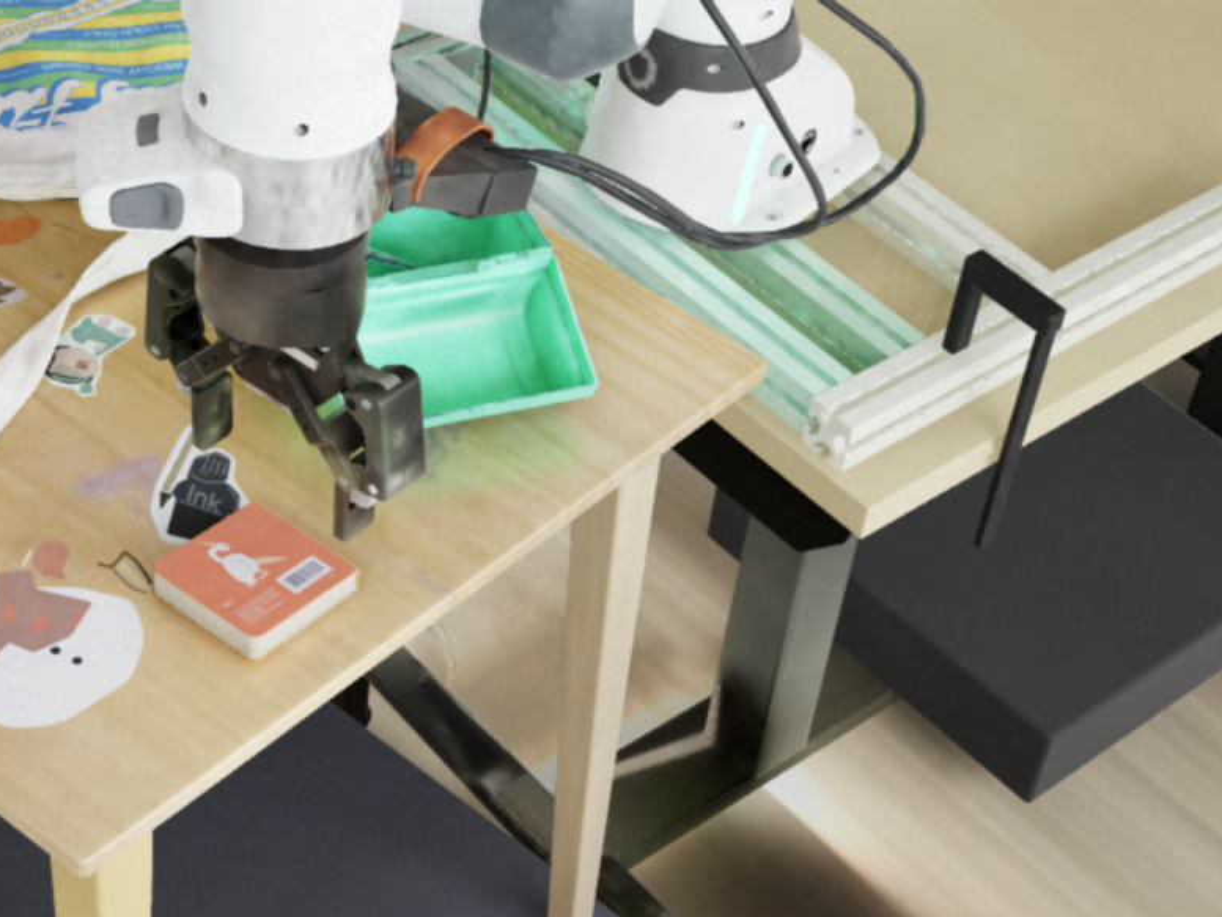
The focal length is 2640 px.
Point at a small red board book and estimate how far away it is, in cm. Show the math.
Pixel: (301, 579)
Edges: (193, 538), (312, 621)
Size in pixels = √((312 − 193)² + (621 − 538)²) = 145 px
True size ≈ 7.1 cm
Depth = focal length × true size ÷ size in pixels = 2640 × 7.1 ÷ 145 = 129.3 cm
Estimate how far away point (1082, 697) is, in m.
2.421
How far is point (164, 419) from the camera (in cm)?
134.9
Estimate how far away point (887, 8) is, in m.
2.133
